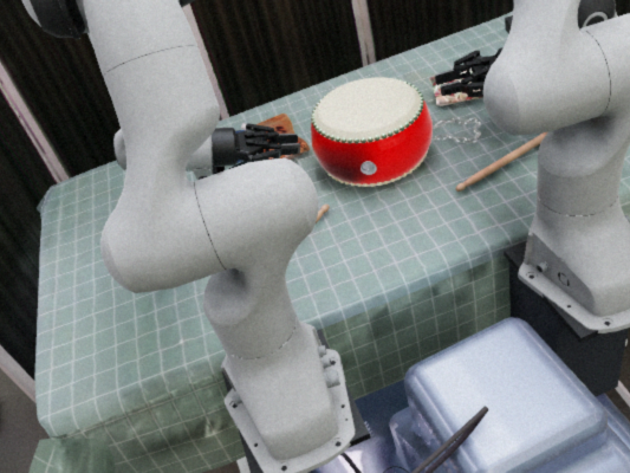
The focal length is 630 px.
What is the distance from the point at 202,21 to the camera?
1.751 meters

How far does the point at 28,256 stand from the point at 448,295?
3.949ft

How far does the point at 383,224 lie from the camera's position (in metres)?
1.167

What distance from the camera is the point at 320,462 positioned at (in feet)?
2.778

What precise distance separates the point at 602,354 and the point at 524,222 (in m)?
0.267

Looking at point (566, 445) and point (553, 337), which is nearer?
point (566, 445)

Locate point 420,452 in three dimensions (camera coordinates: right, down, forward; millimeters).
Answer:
(154, 315, 918)

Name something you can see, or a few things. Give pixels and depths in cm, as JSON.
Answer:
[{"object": "clear plastic chain", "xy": [439, 124], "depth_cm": 133.4}, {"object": "wooden drumstick", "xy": [510, 156], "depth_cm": 119.7}, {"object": "red drum", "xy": [387, 114], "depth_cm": 117.9}]

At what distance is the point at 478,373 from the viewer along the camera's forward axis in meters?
0.869

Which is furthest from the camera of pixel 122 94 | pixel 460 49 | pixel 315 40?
pixel 315 40

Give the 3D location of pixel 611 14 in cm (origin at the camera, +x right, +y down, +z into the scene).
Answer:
(51.8, -38.7, 109.6)

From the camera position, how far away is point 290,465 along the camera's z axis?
2.797 ft

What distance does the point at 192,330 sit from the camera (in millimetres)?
1086

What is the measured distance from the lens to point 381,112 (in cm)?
118.6

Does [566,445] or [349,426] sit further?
[349,426]

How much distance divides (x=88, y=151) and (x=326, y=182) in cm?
86.1

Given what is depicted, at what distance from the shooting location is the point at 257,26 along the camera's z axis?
178.0cm

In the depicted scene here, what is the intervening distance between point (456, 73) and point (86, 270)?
83.4 cm
